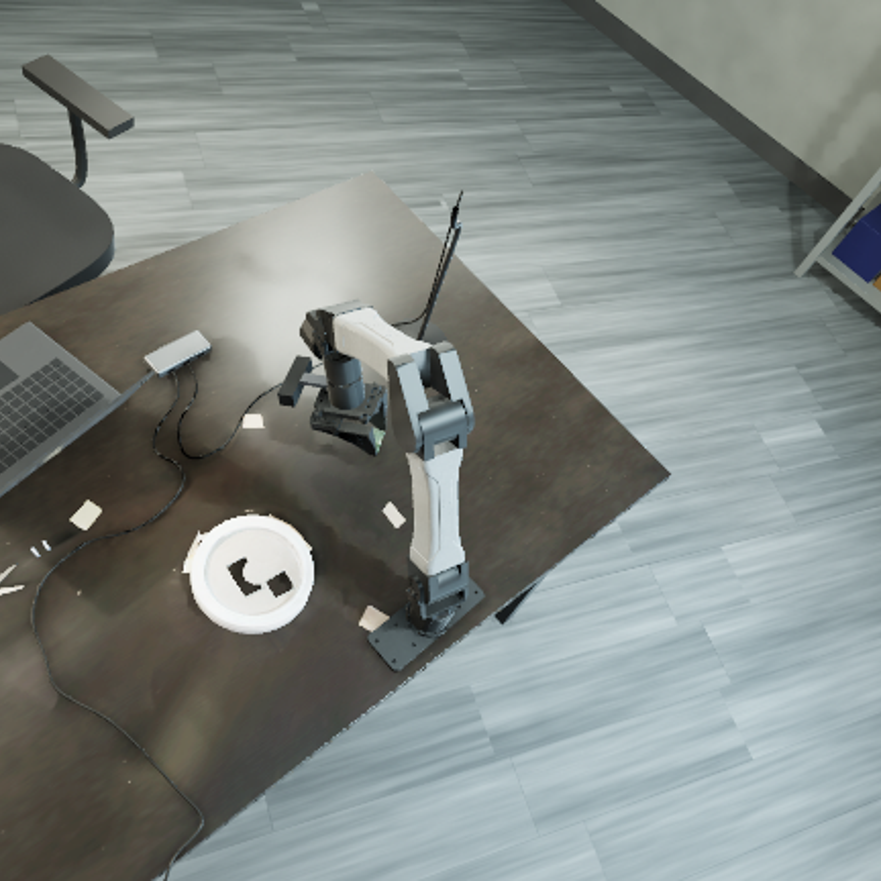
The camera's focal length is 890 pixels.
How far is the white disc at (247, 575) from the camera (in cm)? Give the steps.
Physical size ≈ 18.0 cm
Edge pixels: (191, 575), (313, 575)
Apparent size = 313 - 191 = 122 px
Distance = focal length · physical size / apparent size = 890 · 18.0 / 122 = 131.3 cm
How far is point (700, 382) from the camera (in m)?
2.835
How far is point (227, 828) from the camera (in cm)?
183.6
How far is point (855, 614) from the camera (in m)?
2.483
